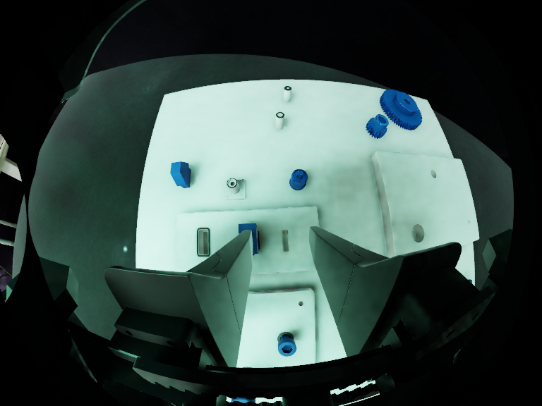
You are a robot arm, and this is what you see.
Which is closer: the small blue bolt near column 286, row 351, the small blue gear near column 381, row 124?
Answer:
The small blue bolt.
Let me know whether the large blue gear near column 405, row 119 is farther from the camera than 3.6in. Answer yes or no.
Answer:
Yes.
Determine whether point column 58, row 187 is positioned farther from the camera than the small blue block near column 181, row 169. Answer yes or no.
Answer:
Yes.
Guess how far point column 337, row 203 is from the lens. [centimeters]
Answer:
Roughly 16cm.
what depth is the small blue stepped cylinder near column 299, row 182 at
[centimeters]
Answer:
Roughly 15cm.
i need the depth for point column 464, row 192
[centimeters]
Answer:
Roughly 15cm.
